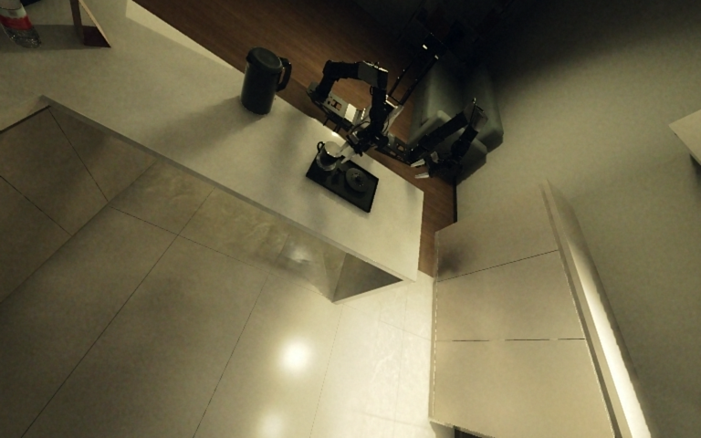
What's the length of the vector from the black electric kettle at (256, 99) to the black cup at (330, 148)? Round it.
Approximately 15 inches.
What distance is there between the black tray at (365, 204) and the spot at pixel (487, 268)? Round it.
Approximately 55 inches.
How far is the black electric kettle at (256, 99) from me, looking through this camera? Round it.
Approximately 40 inches.
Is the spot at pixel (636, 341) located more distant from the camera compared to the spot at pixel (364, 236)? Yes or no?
Yes.
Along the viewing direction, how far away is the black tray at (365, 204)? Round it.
Approximately 47 inches.
